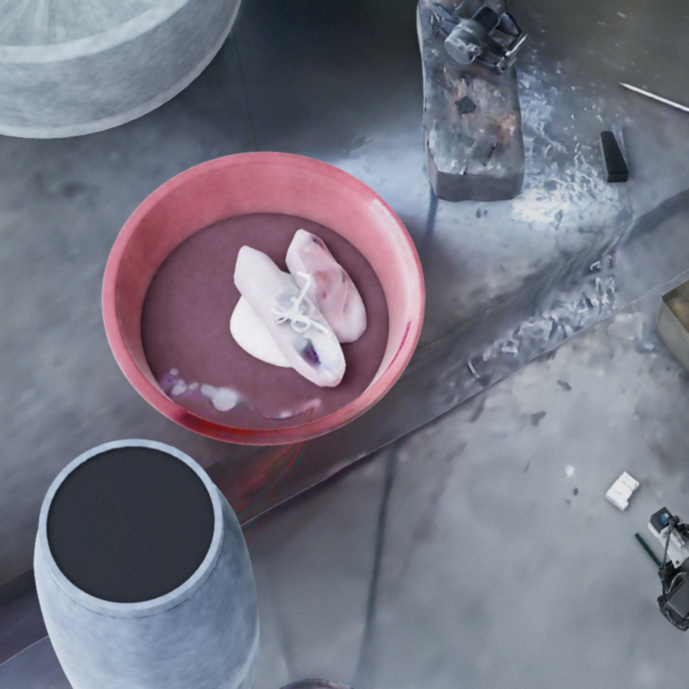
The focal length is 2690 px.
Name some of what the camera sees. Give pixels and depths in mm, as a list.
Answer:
- small black box (613, 154): 4721 mm
- white shoes (331, 302): 4539 mm
- blue-grey cylindrical container (150, 586): 3766 mm
- small white block (624, 486): 4483 mm

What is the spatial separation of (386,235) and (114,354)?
0.504 m

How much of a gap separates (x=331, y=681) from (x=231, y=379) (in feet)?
1.851

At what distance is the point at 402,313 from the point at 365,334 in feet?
0.317

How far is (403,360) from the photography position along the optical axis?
4407 mm

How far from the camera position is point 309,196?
4.604 metres

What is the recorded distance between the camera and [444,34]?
4722mm

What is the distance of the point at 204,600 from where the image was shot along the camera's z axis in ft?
12.521

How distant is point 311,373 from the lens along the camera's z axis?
446.5cm

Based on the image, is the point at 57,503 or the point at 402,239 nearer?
the point at 57,503

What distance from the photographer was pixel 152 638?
12.529 ft

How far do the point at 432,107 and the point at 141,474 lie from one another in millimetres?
1129

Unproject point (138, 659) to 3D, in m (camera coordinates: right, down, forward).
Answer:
(-0.296, 0.451, 3.863)

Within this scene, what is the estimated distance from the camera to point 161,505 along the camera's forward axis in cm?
381.7

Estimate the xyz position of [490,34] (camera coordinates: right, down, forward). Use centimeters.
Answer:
(25.7, -54.5, 473.1)

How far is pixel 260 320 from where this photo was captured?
454.5cm

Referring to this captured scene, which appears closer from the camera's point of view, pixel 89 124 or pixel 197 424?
pixel 197 424

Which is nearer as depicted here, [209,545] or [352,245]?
[209,545]
